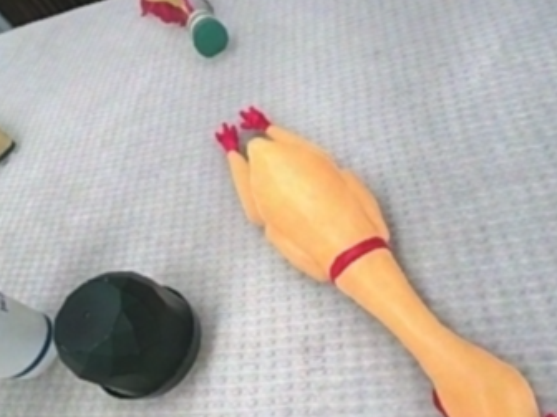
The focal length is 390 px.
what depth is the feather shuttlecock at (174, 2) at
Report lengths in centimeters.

50.2

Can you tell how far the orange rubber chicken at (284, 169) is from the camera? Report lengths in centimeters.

26.5

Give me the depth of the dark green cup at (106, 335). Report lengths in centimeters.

22.0

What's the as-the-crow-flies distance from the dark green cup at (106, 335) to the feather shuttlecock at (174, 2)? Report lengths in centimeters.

41.5

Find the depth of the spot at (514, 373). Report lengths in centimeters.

18.4

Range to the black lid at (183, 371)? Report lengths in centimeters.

25.6

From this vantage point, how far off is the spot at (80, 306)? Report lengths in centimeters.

23.7

